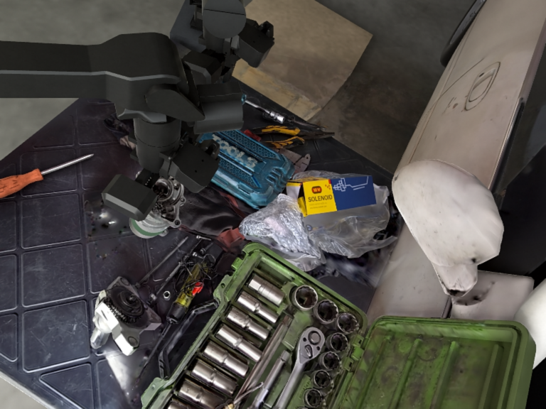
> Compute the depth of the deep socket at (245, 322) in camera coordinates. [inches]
Estimated at 25.0 inches.
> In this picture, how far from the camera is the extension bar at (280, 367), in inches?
Maybe 24.4 inches.
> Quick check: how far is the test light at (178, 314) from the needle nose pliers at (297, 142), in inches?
Approximately 17.7 inches.
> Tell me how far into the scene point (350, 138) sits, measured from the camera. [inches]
71.1 inches.
